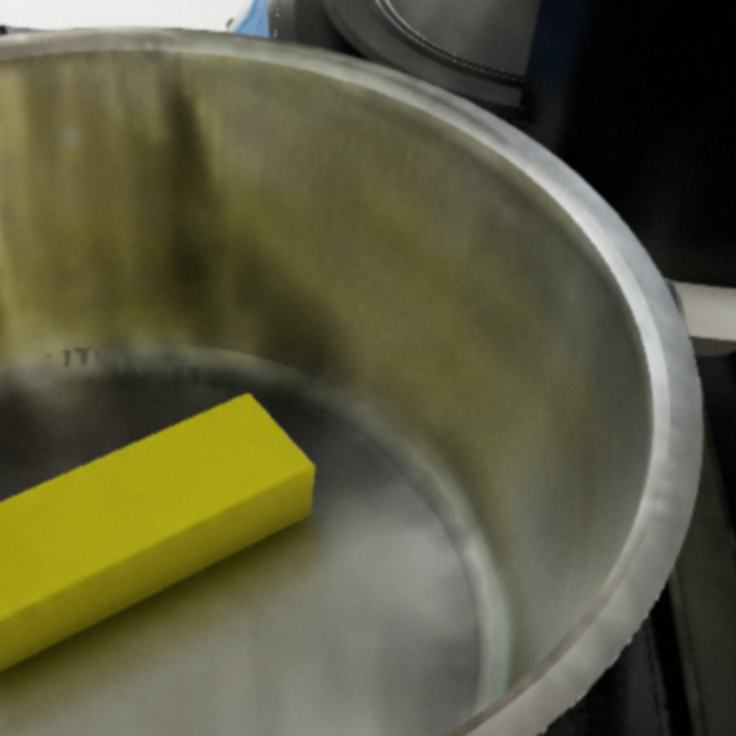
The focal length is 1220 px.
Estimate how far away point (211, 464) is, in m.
0.271
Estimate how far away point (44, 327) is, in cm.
31.2
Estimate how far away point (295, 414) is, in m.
0.308
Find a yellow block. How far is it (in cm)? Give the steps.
Location: (32, 553)
Edges: (89, 463), (154, 592)
Size in the image = sqrt((154 - 89)**2 + (592 - 463)**2) = 144 px
Actual size ~ 3.2 cm
Distance = focal length * actual size / size in the image = 1220 * 3.2 / 144 = 27.1 cm
